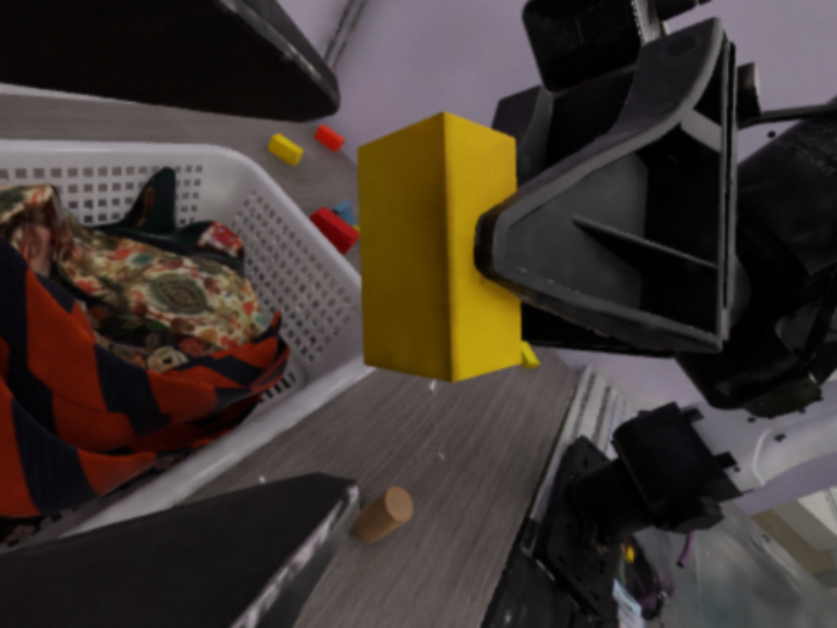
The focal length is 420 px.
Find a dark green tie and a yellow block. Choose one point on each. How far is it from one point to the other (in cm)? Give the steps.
Dark green tie: at (150, 216), depth ≈ 37.0 cm
Yellow block: at (422, 316), depth ≈ 8.2 cm
Offset across the image ≈ 21.0 cm
Depth offset = 37.0 − 8.2 = 28.8 cm
Straight-line distance = √(offset across the image² + depth offset²) = √(21.0² + 28.8²) = 35.6 cm
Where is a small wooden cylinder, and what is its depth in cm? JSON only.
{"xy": [383, 518], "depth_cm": 30.0}
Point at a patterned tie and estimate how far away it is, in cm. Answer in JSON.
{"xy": [209, 232], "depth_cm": 38.1}
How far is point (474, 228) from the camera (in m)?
0.082
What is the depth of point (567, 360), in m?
0.729
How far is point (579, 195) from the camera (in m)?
0.104
